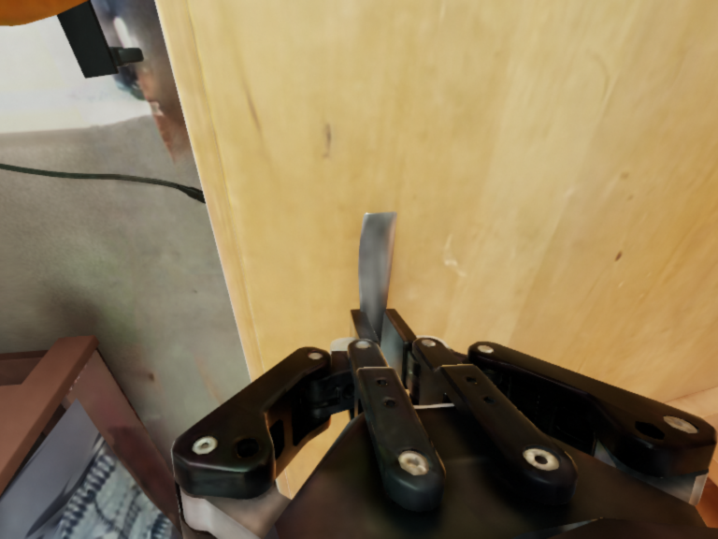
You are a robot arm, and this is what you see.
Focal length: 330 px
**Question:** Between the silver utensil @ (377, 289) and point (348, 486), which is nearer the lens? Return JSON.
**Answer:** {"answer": "point (348, 486)"}

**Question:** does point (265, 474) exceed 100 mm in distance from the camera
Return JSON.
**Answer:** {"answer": false}

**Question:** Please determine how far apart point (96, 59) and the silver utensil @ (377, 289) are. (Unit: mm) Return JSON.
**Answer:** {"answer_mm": 777}

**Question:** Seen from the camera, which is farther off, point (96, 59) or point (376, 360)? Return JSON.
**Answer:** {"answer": "point (96, 59)"}

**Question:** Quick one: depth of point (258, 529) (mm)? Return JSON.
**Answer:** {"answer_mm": 63}

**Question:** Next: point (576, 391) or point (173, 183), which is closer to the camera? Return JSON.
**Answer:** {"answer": "point (576, 391)"}

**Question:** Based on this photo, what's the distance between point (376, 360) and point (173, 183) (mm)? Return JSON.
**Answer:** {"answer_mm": 901}

